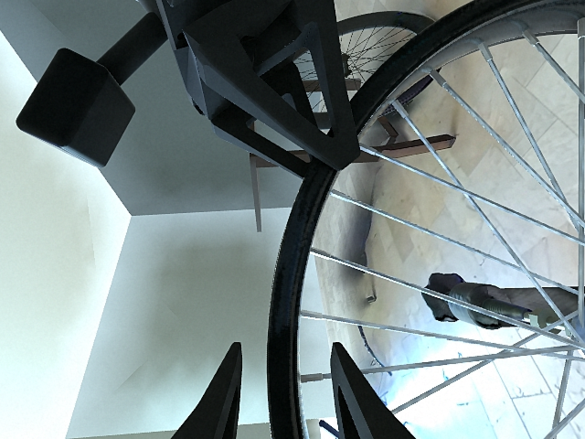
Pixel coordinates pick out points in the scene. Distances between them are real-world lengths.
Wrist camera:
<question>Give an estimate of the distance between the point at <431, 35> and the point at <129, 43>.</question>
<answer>Approximately 157 millimetres.</answer>
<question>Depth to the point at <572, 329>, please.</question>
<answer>Approximately 180 millimetres.</answer>
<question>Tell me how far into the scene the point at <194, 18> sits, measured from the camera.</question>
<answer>Approximately 124 millimetres.</answer>
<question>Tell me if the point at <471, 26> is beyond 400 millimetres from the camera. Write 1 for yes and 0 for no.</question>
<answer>0</answer>
